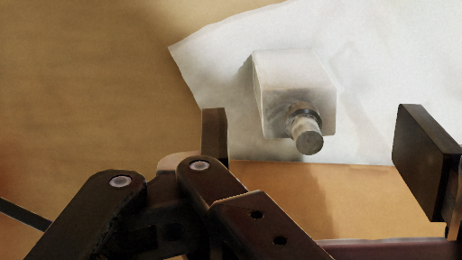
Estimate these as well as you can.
Seen from the camera, the black cable lies at a depth of 9 inches.
The distance separating the spot at (2,51) from the fingertips is 6 inches.
Measured from the fingertips in the gripper frame, the spot at (417,37) lies 3 inches right, 0 inches up and 3 inches forward.
The gripper's remaining advance to be level with the spot at (450,72) is 3 inches.
Aligning the claw with the black cable in the gripper's frame takes 5 inches left and 2 inches down.
The left-right offset of the spot at (450,72) with respect to the end effector is 4 inches right.
